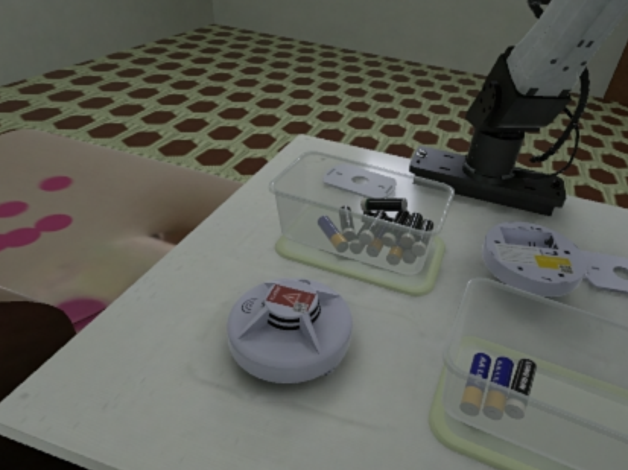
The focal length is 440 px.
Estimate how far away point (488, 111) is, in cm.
49.2
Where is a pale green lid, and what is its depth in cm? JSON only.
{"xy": [386, 277], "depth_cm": 42.6}
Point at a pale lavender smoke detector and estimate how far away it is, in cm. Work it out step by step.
Pixel: (520, 262)
Edge pixels: (483, 241), (583, 275)
Apparent span = √((583 − 483)² + (275 − 241)²) = 106 px
True span ≈ 9.4 cm
Distance = focal length × true span / apparent span = 440 × 9.4 / 106 = 39.0 cm
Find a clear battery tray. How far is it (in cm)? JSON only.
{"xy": [315, 180], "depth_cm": 49.7}
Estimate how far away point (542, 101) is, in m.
0.463
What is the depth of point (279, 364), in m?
0.308
